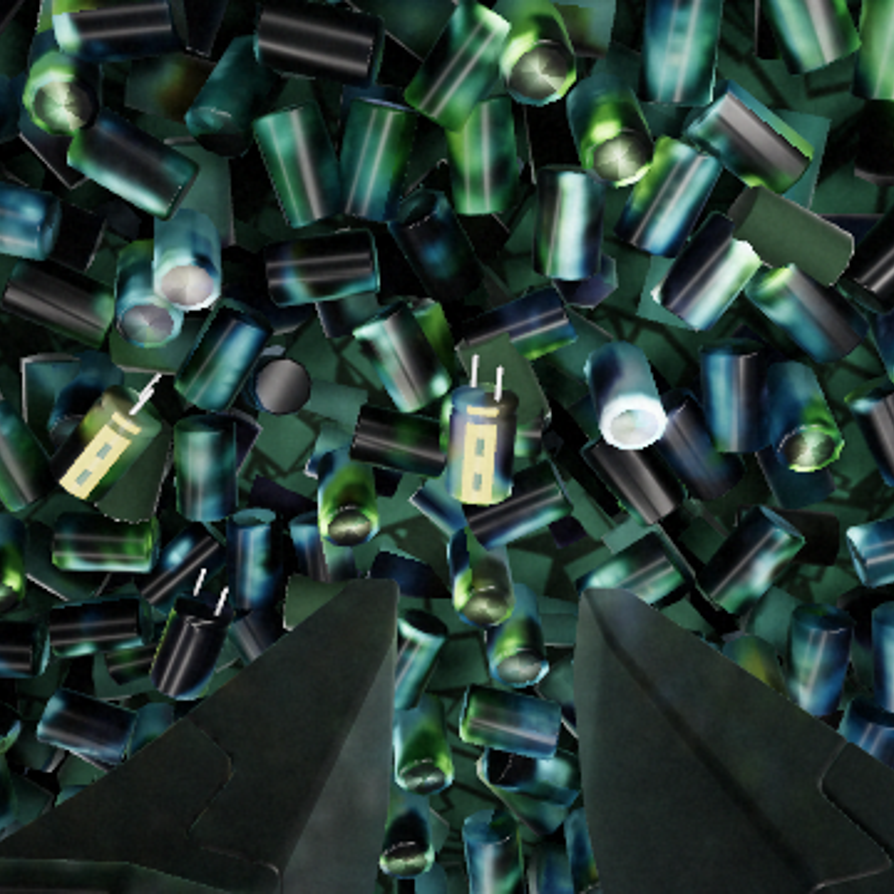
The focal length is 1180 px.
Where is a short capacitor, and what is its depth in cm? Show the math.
Location: (475, 475)
Edge pixels: (477, 504), (485, 382)
Apparent size = sqrt((485 - 477)^2 + (504 - 382)^2) = 122 px
Real size ≈ 1.5 cm
Depth = focal length * real size / apparent size = 1180 * 1.5 / 122 = 14.5 cm
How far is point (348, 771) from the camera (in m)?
0.08
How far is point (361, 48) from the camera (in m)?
0.13
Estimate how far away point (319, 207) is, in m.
0.14
